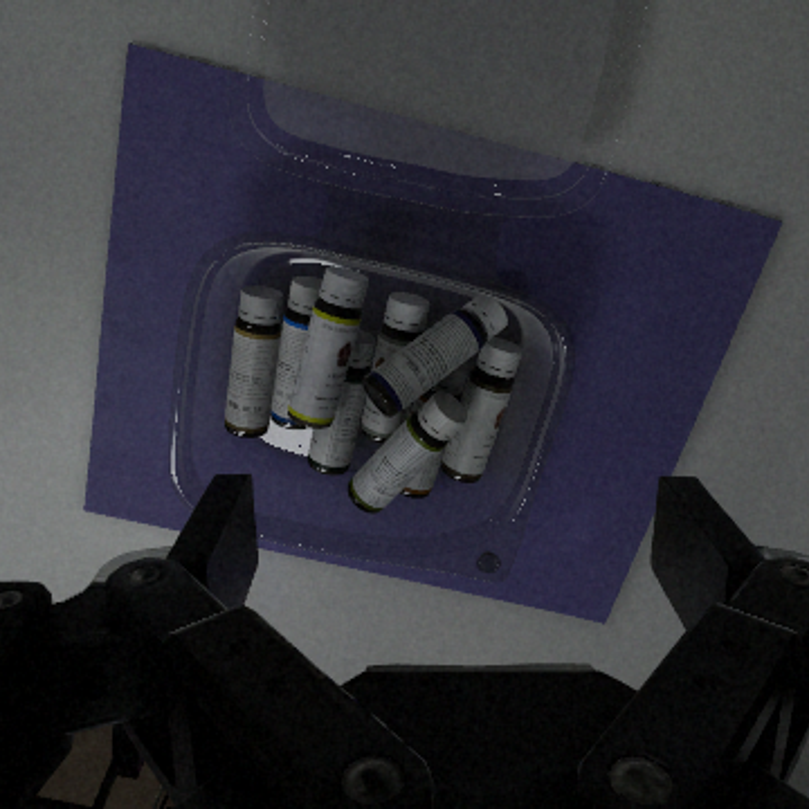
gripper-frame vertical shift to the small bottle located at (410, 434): 65 mm down
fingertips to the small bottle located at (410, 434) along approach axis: 206 mm
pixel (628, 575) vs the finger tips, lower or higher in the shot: lower
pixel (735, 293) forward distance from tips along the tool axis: 247 mm
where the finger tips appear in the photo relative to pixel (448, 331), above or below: below
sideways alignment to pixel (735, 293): 160 mm right
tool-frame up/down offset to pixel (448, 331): 14 mm down
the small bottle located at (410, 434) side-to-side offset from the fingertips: 10 mm left
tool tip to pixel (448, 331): 216 mm
